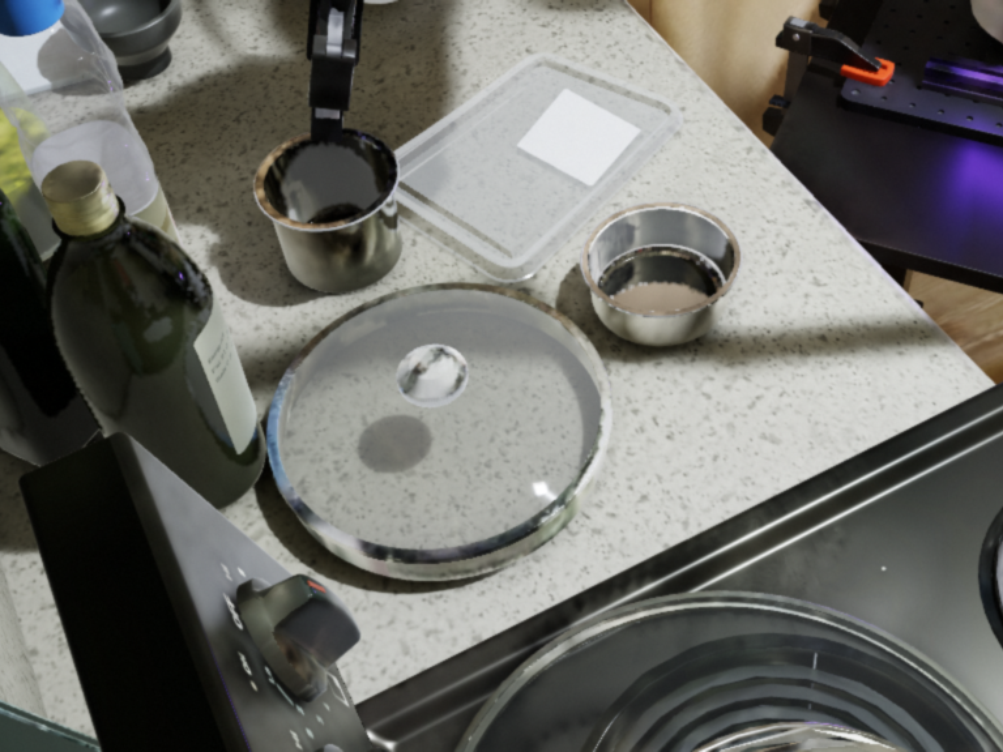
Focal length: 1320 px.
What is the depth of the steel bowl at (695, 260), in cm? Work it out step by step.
Real span ≈ 10.7 cm
Edge pixels: (581, 273), (739, 273)
Span in pixels = 739 − 581 = 158 px
Depth = focal length × real span / span in pixels = 1320 × 10.7 / 158 = 89.4 cm
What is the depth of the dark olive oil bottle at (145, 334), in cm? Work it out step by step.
Real span ≈ 9.1 cm
Edge pixels: (68, 373), (217, 298)
Span in pixels = √((217 − 68)² + (373 − 298)²) = 167 px
Depth = focal length × real span / span in pixels = 1320 × 9.1 / 167 = 71.9 cm
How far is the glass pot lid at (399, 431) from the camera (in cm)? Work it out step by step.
Real span ≈ 22.1 cm
Edge pixels: (266, 431), (611, 431)
Span in pixels = 611 − 266 = 345 px
Depth = focal length × real span / span in pixels = 1320 × 22.1 / 345 = 84.6 cm
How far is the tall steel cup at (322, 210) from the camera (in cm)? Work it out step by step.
Real span ≈ 9.3 cm
Edge pixels: (263, 213), (397, 208)
Span in pixels = √((397 − 263)² + (213 − 208)²) = 134 px
Depth = focal length × real span / span in pixels = 1320 × 9.3 / 134 = 91.6 cm
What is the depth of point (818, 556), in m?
0.751
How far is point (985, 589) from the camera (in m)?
0.733
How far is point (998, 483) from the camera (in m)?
0.776
